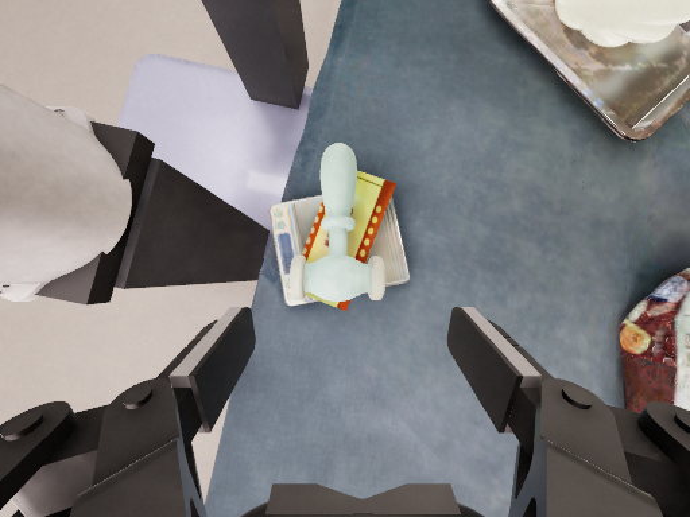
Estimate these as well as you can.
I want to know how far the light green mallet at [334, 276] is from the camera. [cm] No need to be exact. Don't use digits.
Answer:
sixteen centimetres
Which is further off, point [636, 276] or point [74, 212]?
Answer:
point [636, 276]
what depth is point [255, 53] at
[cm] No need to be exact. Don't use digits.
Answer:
fifty centimetres
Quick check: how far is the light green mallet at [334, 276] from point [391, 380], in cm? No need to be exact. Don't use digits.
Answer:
fourteen centimetres
